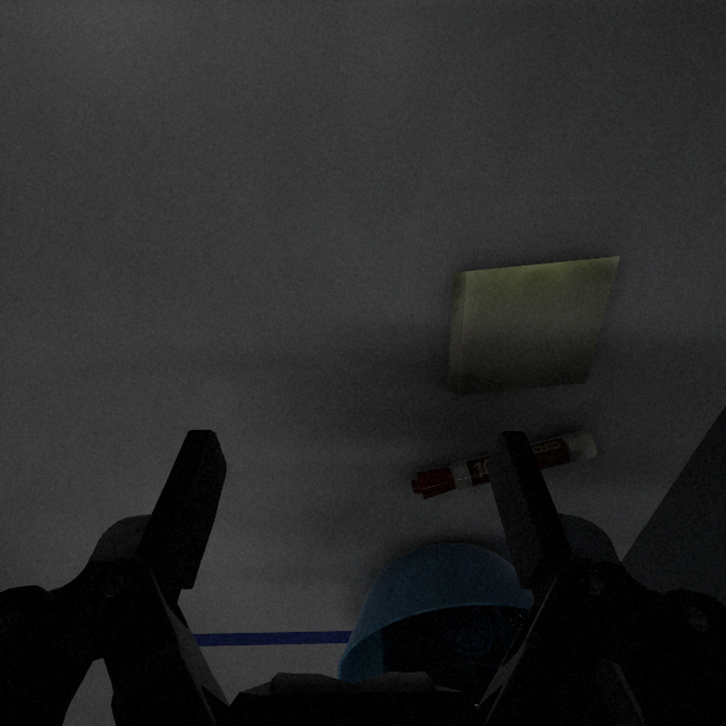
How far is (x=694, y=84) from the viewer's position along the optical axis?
17.2 centimetres

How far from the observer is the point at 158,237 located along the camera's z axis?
19.2cm

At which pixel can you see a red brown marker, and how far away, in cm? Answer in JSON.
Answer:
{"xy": [557, 454], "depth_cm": 25.9}

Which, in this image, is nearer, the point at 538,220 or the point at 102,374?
the point at 538,220

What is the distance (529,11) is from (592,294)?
0.12 meters

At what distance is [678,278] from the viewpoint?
0.22 meters

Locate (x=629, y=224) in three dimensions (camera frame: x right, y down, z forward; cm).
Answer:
(13.3, -7.0, 20.1)

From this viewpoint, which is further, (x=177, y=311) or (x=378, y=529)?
(x=378, y=529)

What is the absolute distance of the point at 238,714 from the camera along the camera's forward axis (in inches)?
2.85

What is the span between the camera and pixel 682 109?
6.95 inches

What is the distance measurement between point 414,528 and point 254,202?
0.26m

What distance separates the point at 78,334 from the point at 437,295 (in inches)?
7.59

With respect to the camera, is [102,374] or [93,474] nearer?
[102,374]

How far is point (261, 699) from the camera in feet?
0.24

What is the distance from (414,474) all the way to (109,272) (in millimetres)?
221

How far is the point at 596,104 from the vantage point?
17.4 cm

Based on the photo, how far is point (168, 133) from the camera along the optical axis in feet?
0.56

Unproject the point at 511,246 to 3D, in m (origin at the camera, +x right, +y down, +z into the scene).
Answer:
(0.075, -0.059, 0.204)
